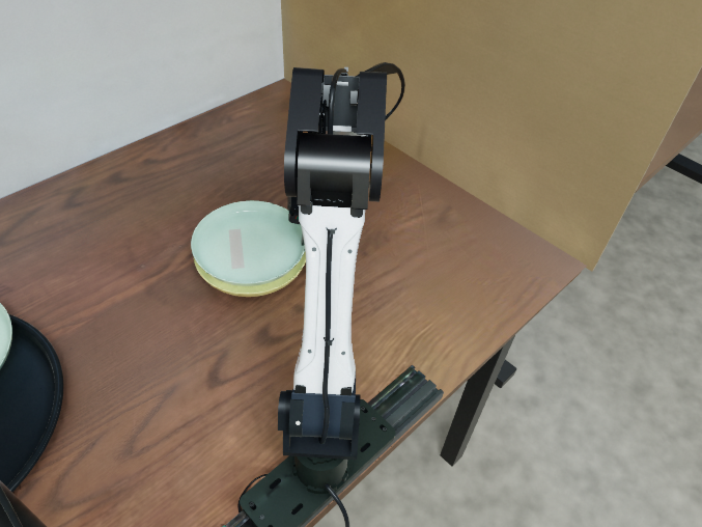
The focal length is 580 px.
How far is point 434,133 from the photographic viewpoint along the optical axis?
1110 millimetres

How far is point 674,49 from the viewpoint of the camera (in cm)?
73.4

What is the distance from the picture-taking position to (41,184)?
108.5 cm

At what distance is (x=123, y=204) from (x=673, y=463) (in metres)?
1.515

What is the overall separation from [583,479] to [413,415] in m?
0.973

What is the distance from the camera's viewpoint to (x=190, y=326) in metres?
0.882

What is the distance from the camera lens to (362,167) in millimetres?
530

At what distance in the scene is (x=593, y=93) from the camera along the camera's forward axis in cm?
84.1

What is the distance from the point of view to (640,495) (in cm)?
148.6

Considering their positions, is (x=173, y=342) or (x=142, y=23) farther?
(x=142, y=23)

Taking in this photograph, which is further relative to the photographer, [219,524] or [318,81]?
[219,524]

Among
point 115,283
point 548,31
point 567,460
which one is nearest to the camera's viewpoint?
point 548,31

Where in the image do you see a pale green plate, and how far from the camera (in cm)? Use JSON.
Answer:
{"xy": [235, 246], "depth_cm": 96.4}

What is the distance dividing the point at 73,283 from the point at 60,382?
0.661ft

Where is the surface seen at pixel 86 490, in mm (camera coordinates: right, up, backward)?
(-324, -278, -709)

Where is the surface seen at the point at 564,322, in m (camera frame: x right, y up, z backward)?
(0.686, -0.188, -1.859)

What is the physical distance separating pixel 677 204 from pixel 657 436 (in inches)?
42.21

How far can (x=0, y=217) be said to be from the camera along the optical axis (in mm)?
1021
